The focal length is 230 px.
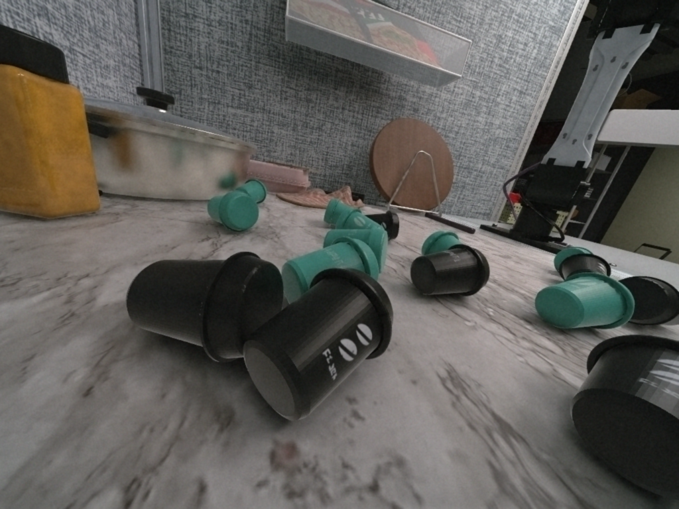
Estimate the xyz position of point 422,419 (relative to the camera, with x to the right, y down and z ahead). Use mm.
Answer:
(25, 51, 71)

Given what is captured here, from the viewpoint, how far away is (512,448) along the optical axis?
0.067 metres

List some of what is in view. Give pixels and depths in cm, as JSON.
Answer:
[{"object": "patterned cloth", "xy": [316, 198], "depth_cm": 47.1}, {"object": "black coffee capsule", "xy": [339, 309], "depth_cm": 6.6}]

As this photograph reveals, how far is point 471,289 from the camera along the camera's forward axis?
0.498 feet

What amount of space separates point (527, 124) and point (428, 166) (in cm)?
44.0

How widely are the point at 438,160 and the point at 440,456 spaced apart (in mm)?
681

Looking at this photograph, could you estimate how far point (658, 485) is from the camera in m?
0.058

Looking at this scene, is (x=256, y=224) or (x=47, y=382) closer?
(x=47, y=382)

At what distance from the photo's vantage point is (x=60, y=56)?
0.148 meters

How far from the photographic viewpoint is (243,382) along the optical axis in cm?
7.2

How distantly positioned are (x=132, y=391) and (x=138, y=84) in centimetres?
70.2

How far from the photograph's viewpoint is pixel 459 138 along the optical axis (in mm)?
713

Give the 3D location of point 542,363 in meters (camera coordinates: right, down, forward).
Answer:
(0.095, 0.051, 0.107)

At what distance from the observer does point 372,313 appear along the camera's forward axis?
0.235ft

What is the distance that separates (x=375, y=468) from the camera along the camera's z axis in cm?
5.6

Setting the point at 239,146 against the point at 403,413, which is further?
the point at 239,146

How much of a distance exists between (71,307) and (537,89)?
3.557 feet

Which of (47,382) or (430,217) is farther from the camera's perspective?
(430,217)
